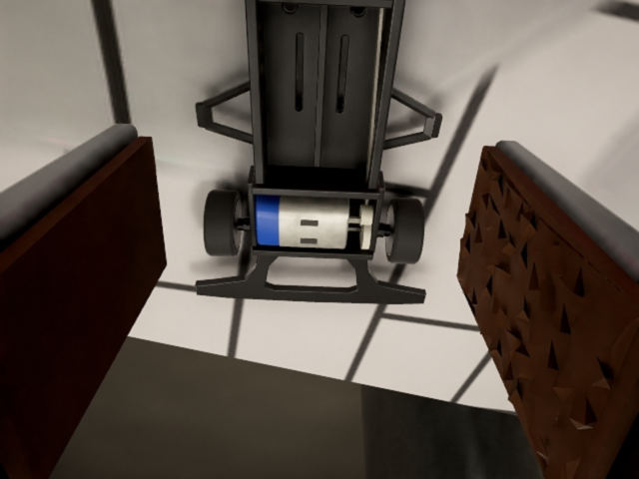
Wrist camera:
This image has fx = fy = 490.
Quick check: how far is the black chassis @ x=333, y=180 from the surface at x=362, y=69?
The actual distance between the black chassis @ x=333, y=180 and the surface at x=362, y=69 is close to 3.1 centimeters.

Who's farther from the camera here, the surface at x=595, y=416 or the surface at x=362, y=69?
Comparing how far the surface at x=595, y=416 and the surface at x=362, y=69 are from the camera, the farther is the surface at x=362, y=69.

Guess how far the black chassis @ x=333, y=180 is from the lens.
The image puts the black chassis @ x=333, y=180 at a depth of 14.1 centimeters.

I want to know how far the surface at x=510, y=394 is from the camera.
Relative to the camera, the surface at x=510, y=394 sits at a depth of 6.3 centimeters.

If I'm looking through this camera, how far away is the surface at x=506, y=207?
Relative to the camera, the surface at x=506, y=207 sits at a depth of 6.8 centimeters.

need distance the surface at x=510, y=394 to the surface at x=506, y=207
The estimated distance from the surface at x=506, y=207 to the surface at x=510, y=394 is 2.5 centimeters.

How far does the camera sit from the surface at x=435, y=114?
In this image, the depth of the surface at x=435, y=114 is roughly 13.2 centimeters.

